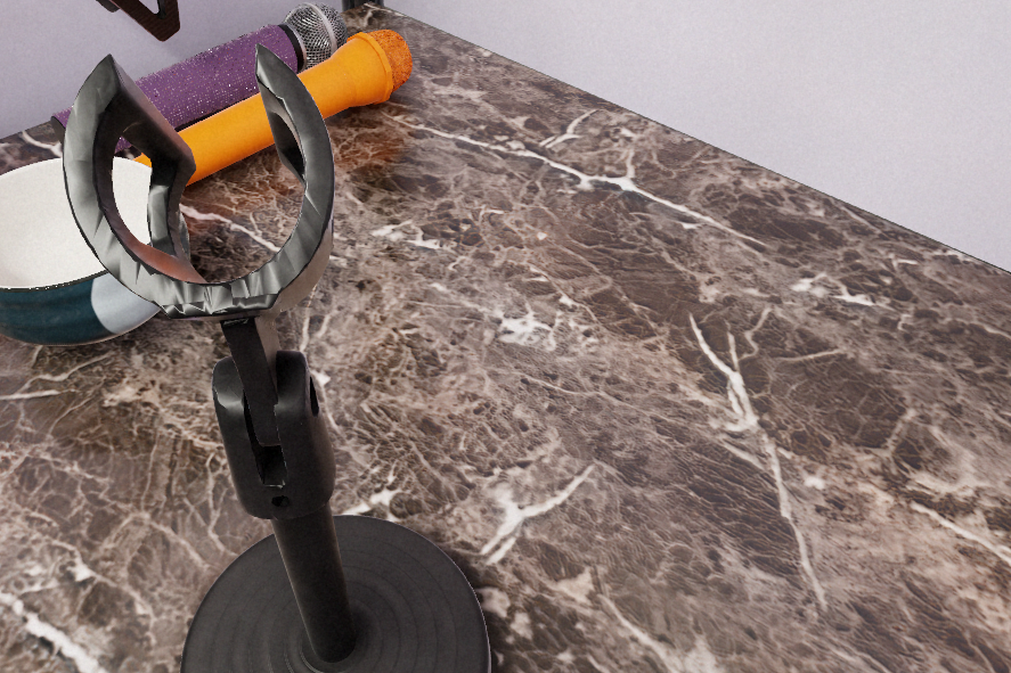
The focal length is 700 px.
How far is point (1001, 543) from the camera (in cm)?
29.8
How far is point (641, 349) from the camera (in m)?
0.373
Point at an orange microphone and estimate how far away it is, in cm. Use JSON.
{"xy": [381, 54], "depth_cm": 50.5}
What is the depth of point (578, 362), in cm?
36.6
